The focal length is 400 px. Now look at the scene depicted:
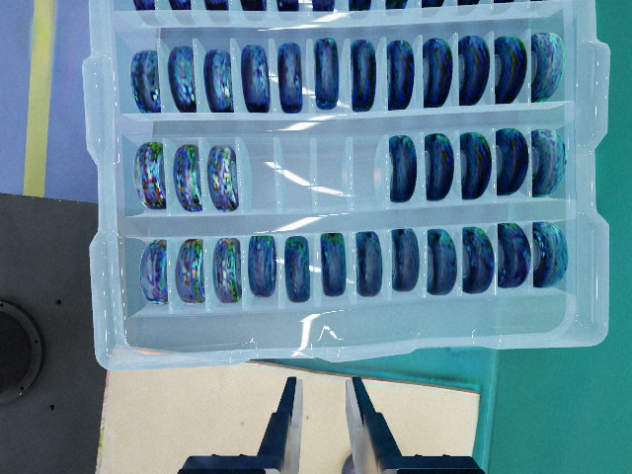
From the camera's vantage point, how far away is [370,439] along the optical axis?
12.9 cm

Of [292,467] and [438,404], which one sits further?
[438,404]

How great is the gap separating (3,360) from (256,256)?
0.662 meters

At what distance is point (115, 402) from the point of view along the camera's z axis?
282 millimetres

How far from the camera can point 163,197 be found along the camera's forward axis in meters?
0.252

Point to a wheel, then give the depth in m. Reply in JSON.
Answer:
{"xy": [545, 255], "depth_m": 0.245}

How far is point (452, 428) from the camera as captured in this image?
28.6cm

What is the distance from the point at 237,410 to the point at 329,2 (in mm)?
280

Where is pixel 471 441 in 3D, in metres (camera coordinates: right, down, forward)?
(0.112, 0.148, 0.286)

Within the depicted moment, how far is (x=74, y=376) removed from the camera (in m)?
0.735

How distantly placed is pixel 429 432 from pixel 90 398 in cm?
69.2

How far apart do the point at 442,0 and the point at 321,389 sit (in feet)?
0.890

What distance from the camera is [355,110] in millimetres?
260

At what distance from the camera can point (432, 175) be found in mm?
245

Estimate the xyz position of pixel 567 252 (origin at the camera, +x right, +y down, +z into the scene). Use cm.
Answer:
(15.4, 0.9, 24.3)

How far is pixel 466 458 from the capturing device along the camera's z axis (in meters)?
0.111

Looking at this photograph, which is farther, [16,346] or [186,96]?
[16,346]

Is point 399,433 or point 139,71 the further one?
point 399,433
